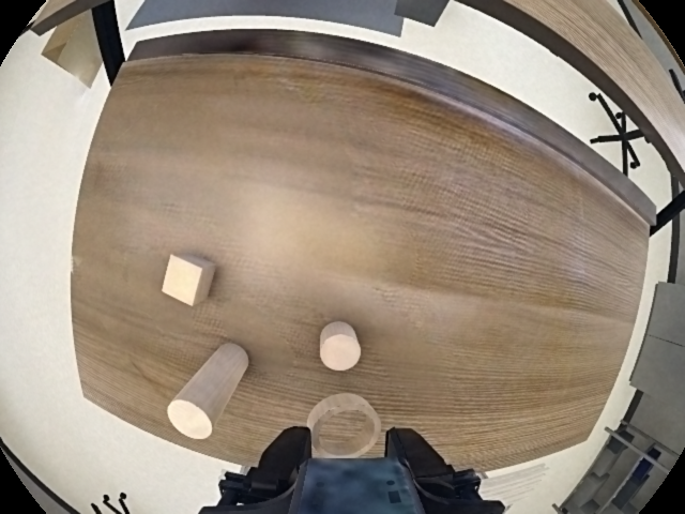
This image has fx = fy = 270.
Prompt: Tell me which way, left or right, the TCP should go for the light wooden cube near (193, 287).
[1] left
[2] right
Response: 1

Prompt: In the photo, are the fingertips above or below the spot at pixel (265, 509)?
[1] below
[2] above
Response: 2

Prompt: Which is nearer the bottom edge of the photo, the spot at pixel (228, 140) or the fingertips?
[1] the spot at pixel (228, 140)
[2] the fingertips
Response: 2

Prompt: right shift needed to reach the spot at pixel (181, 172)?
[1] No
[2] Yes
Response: 1

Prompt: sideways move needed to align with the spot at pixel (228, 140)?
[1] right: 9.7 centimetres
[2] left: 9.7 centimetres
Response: 2

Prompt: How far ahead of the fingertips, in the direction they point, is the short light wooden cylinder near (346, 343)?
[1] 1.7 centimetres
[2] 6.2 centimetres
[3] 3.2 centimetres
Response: 2

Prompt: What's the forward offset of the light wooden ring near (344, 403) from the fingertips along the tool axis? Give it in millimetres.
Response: 14 millimetres

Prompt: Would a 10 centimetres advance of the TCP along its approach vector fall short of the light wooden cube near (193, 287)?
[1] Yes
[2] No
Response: 2

